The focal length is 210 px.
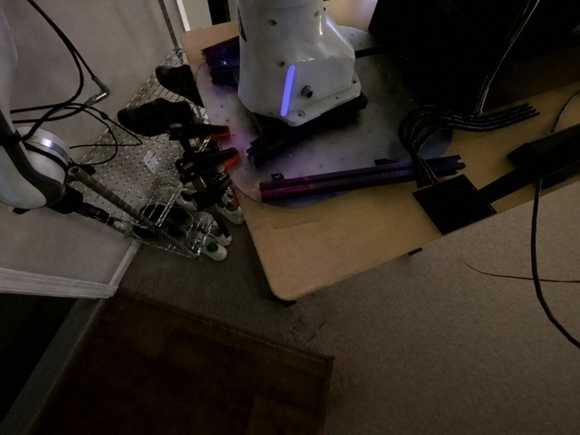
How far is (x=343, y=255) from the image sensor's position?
325mm

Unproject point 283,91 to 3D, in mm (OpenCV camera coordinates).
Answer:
(-14, -190, 319)

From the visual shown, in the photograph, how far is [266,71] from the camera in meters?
0.30

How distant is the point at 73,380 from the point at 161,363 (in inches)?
16.00

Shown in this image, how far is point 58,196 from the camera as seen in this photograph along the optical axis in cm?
39.1

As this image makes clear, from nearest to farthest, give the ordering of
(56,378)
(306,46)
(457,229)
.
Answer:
(306,46) < (457,229) < (56,378)

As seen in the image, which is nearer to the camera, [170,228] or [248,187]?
[248,187]

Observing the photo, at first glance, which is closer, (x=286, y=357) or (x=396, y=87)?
(x=396, y=87)

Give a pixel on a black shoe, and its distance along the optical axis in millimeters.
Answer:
(143, 119), 748 millimeters

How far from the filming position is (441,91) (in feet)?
1.50

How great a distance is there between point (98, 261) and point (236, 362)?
2.718 feet

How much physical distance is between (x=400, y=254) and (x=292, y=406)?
3.453 ft

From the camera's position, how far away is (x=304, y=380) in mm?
1028

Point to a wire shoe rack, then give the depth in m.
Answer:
[75,174], 0.375 m

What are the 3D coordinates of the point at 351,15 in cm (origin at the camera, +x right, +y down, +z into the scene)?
(15.3, -53.6, 58.3)

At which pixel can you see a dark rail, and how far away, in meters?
(306, 183), 0.340 meters

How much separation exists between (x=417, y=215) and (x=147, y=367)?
1.31m

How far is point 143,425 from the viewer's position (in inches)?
34.84

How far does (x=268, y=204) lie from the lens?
339mm

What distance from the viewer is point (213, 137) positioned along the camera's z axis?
1.221 ft
